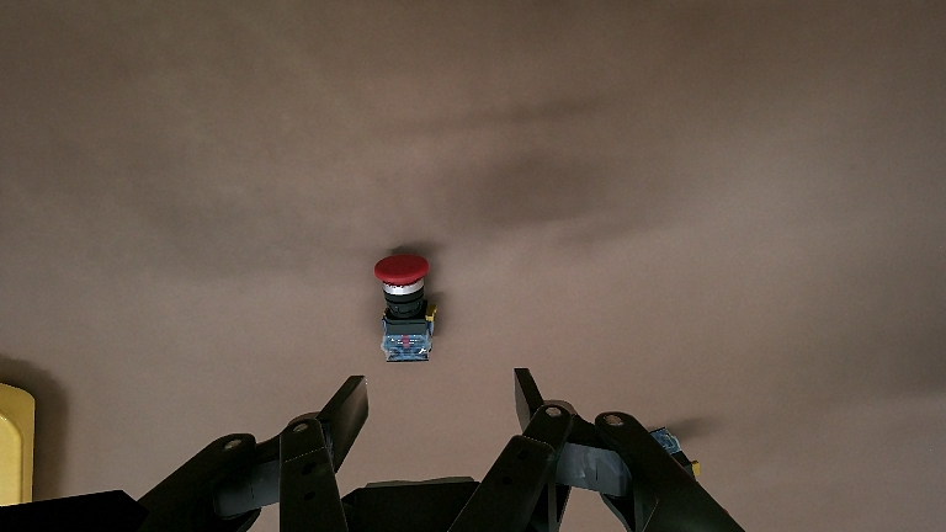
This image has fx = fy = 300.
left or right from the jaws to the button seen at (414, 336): Left
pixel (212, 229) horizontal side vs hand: Left
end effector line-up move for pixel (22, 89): 25.9 cm left / 16.7 cm up
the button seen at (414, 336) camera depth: 22.1 cm
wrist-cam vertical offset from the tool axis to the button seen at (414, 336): 0.4 cm up
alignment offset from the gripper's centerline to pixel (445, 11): 0.1 cm left / 20.9 cm up
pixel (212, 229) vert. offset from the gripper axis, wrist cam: 8.3 cm up
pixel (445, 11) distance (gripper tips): 21.3 cm
